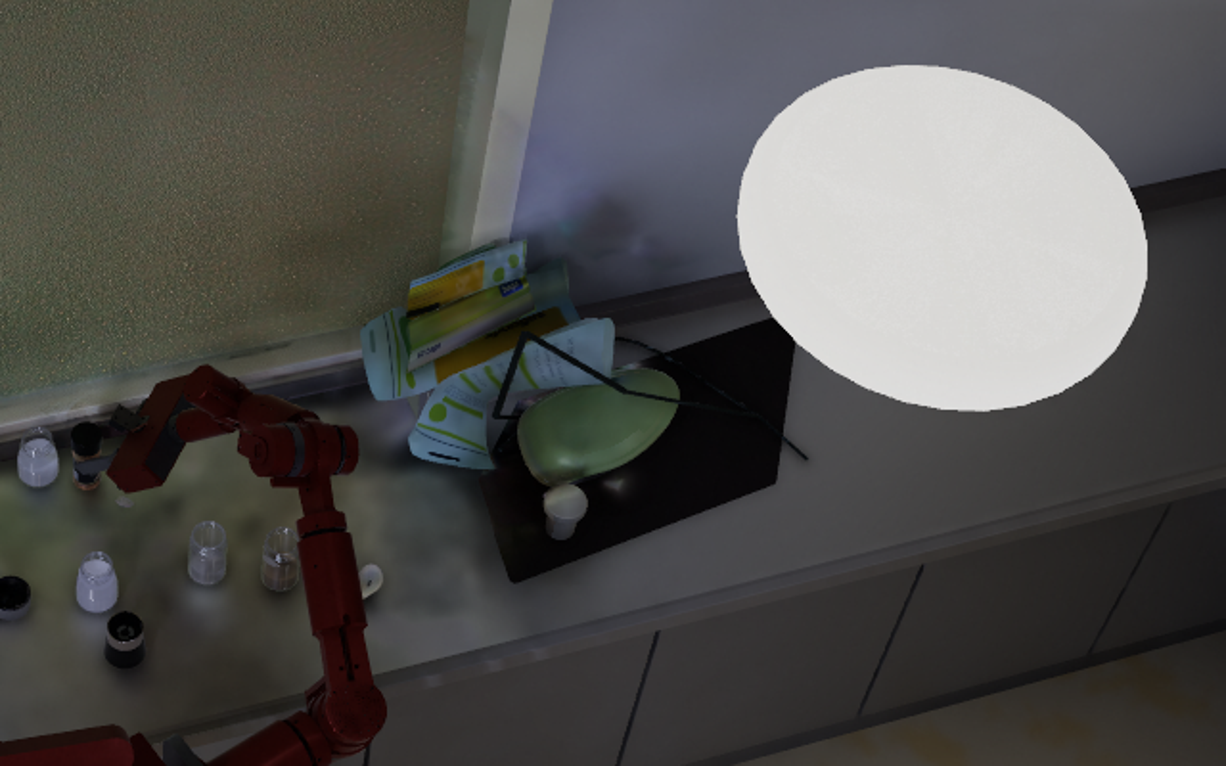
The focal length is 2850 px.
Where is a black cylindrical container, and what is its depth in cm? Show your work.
Location: (117, 648)
Edges: (124, 611), (124, 668)
Size in pixels = 668 − 611 = 57 px
Physical size ≈ 7.6 cm
Distance from the camera = focal length × physical size / size in pixels = 2850 × 7.6 / 57 = 380.0 cm
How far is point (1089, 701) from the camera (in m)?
4.838
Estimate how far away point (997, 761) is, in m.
4.744
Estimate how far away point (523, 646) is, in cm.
386.8
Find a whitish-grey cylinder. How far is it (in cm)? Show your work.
Location: (564, 516)
Edges: (566, 482), (566, 539)
Size in pixels = 539 − 482 = 57 px
Physical size ≈ 8.4 cm
Distance from the camera = focal length × physical size / size in pixels = 2850 × 8.4 / 57 = 420.0 cm
